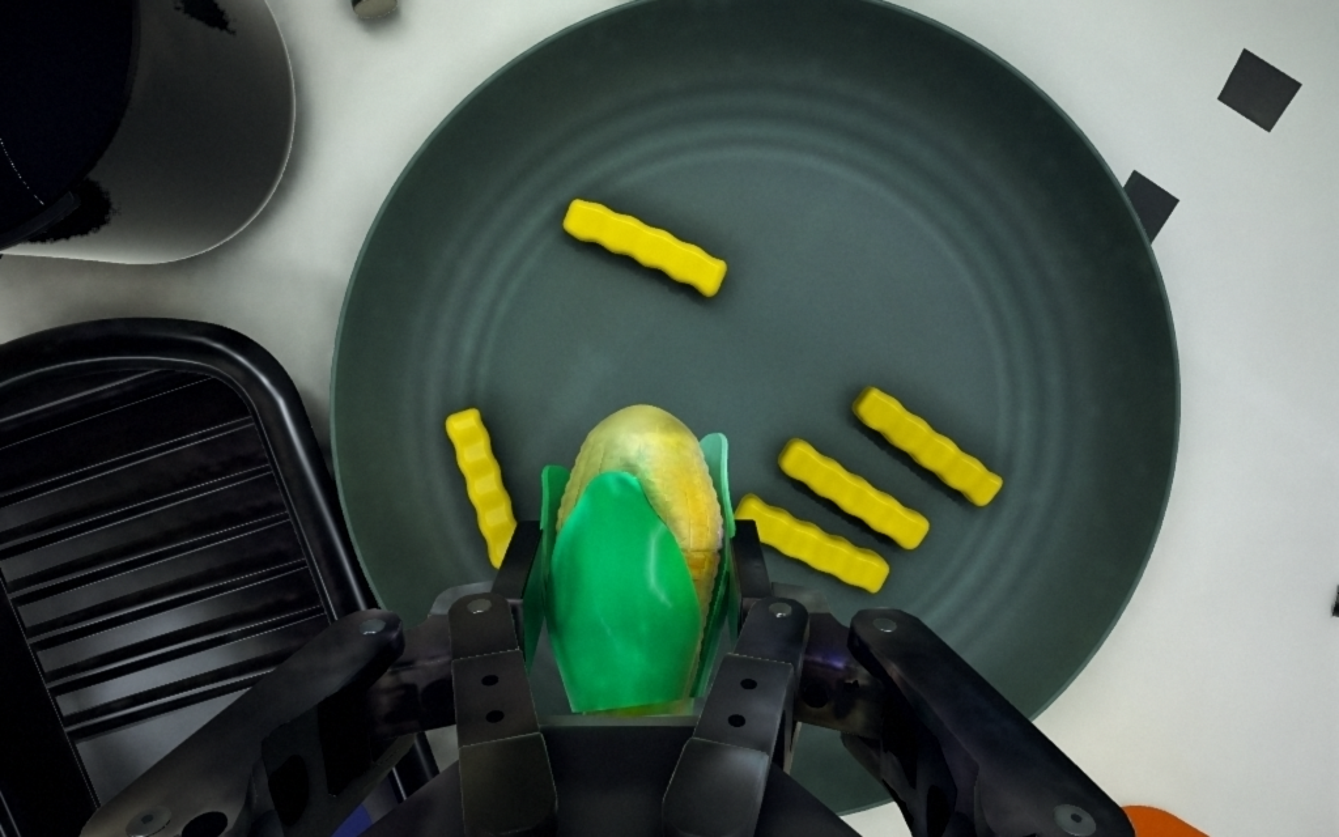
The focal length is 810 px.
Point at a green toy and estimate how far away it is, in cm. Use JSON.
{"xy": [606, 578], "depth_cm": 17.1}
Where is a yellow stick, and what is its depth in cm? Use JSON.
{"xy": [702, 279], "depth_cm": 25.0}
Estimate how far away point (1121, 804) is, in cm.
28.8
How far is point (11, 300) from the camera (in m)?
0.277
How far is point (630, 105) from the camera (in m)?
0.250
